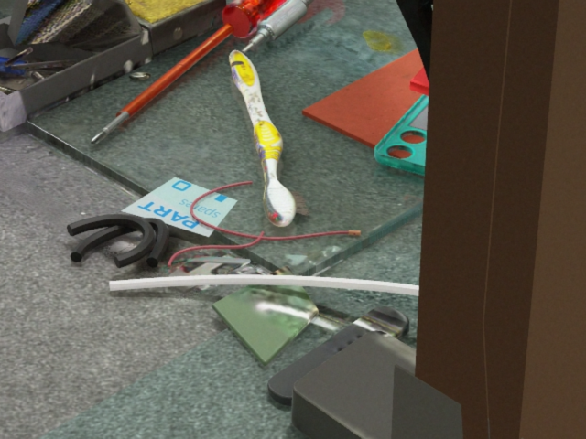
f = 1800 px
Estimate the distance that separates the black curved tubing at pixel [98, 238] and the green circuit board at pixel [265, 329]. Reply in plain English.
The 3D distance between the black curved tubing at pixel [98, 238] and the green circuit board at pixel [265, 329] comes to 11.1 cm.

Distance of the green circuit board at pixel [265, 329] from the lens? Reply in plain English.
The camera depth at the green circuit board at pixel [265, 329] is 79.3 cm.

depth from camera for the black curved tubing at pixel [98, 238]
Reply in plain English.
In this image, the depth of the black curved tubing at pixel [98, 238] is roughly 85.8 cm.

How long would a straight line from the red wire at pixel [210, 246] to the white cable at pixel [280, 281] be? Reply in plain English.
The estimated distance from the white cable at pixel [280, 281] to the red wire at pixel [210, 246] is 5.1 cm.

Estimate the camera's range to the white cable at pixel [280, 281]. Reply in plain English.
Along the camera's viewing axis, the white cable at pixel [280, 281] is 81.5 cm out.

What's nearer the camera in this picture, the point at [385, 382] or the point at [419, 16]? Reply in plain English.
Of the point at [385, 382] and the point at [419, 16], the camera is closer to the point at [385, 382].

